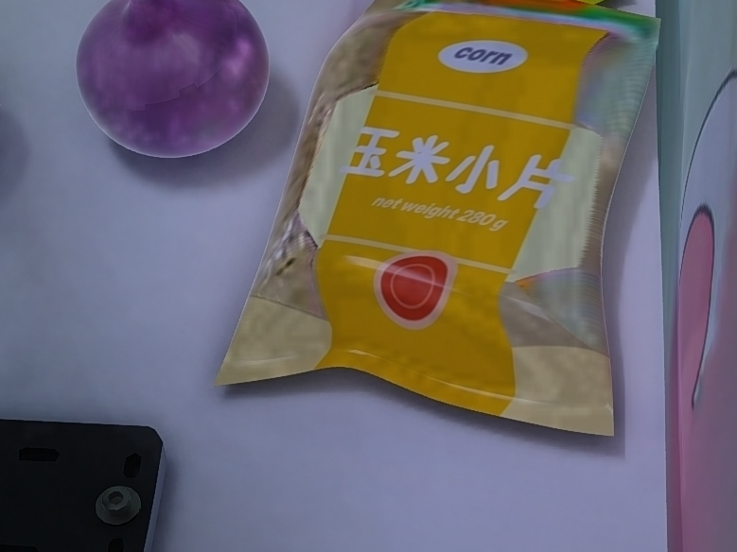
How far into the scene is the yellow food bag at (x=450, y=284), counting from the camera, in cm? Maybe 70.0cm.
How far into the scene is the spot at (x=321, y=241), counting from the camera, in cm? Maybe 71.7cm.
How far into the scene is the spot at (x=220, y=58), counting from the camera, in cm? Maybe 75.3cm.
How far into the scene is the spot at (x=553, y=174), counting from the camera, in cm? Maybe 73.2cm.
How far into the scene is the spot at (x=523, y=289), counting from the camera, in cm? Maybe 69.9cm.
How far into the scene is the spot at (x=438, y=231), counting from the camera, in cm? Maybe 71.4cm.
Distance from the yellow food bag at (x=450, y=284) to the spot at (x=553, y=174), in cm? Just about 6.8cm.
